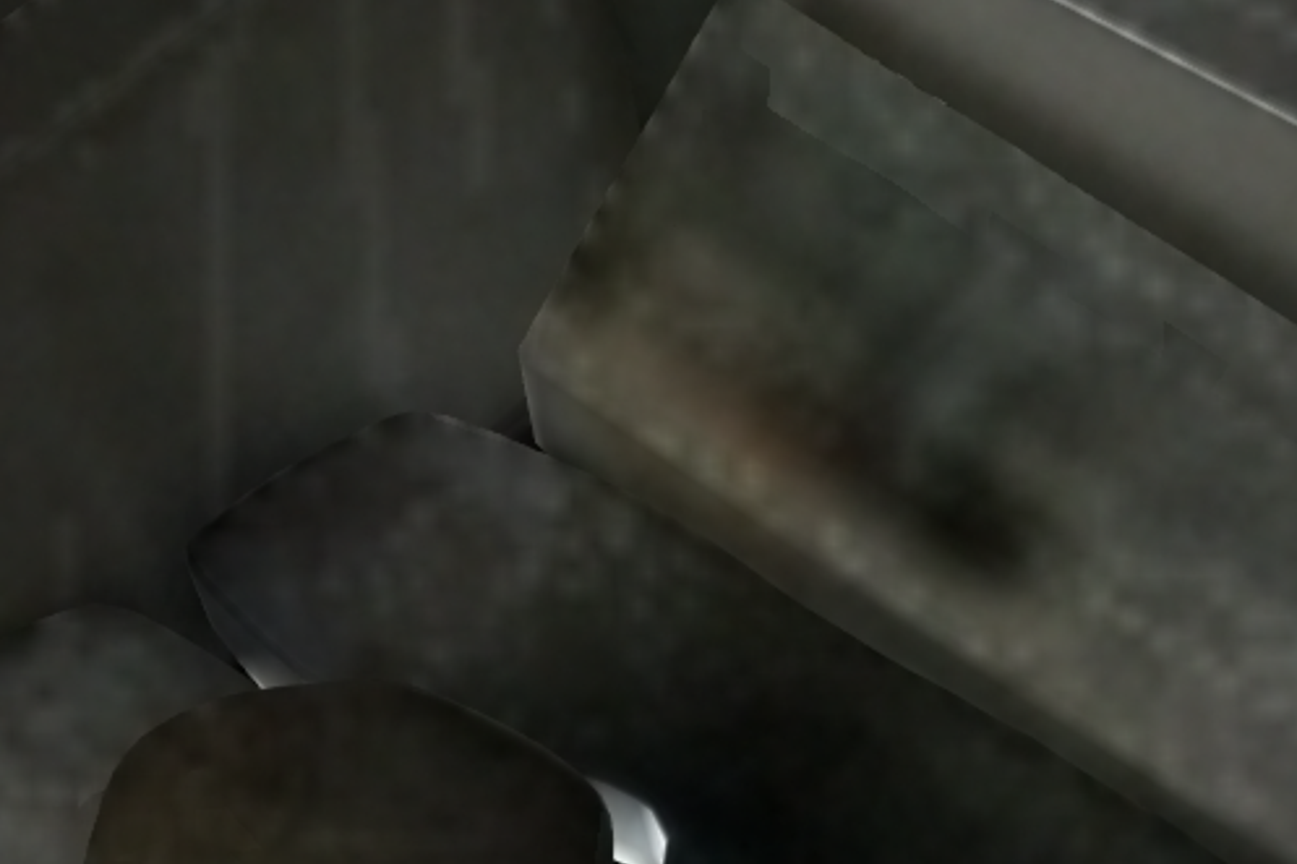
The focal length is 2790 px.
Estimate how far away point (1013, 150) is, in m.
0.235
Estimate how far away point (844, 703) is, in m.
0.240
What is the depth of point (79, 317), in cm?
23.8
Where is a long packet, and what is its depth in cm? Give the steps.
Location: (799, 233)
Edges: (997, 720), (1255, 299)
Size in the image = sqrt((1255 - 997)^2 + (720 - 299)^2) = 494 px
Real size: about 4.3 cm
Depth = focal length * real size / size in the image = 2790 * 4.3 / 494 = 24.3 cm
